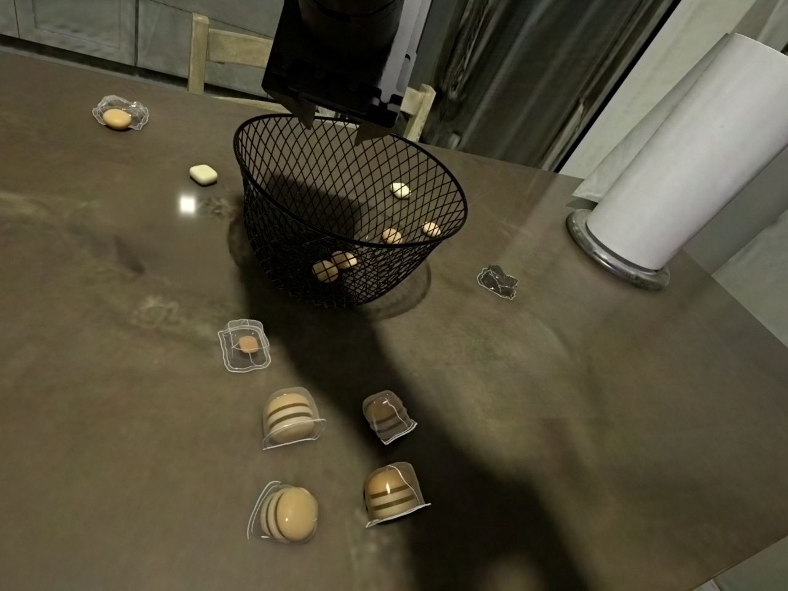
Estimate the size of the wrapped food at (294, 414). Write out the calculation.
Real size ≈ 3.5 cm
Edges: (262, 421), (317, 410)
Size in pixels = sqrt((317 - 262)^2 + (421 - 410)^2) = 56 px
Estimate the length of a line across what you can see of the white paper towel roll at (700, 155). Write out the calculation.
Real size ≈ 16.9 cm
Edges: (652, 108), (739, 193)
Size in pixels = sqrt((739 - 652)^2 + (193 - 108)^2) = 122 px
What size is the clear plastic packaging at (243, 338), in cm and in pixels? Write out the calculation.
Real size ≈ 3.8 cm
Edges: (239, 319), (250, 371)
Size in pixels = sqrt((250 - 239)^2 + (371 - 319)^2) = 53 px
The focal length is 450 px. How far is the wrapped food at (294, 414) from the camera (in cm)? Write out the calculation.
Distance from the camera = focal length * real size / size in pixels = 450 * 3.5 / 56 = 28.1 cm
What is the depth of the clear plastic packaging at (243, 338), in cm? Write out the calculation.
Distance from the camera = focal length * real size / size in pixels = 450 * 3.8 / 53 = 32.3 cm
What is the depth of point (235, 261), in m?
0.394
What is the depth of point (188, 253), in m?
0.379
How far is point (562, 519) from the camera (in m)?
0.337
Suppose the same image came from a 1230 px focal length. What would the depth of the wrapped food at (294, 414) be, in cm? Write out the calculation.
Distance from the camera = focal length * real size / size in pixels = 1230 * 3.5 / 56 = 76.9 cm
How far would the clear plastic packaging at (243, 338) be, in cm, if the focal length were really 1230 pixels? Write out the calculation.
Distance from the camera = focal length * real size / size in pixels = 1230 * 3.8 / 53 = 88.2 cm
